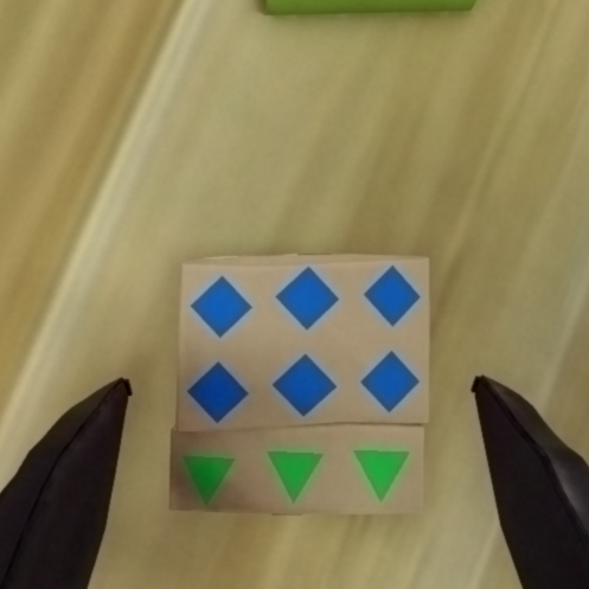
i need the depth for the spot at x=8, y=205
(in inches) 5.9in
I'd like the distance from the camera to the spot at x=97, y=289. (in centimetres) 15.0cm
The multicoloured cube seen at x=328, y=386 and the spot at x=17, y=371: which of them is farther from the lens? The spot at x=17, y=371
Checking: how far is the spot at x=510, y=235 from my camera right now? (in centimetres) 15.0cm
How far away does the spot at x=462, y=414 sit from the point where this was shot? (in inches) 5.9in
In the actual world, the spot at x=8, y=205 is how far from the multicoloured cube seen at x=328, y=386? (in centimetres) 13.1cm
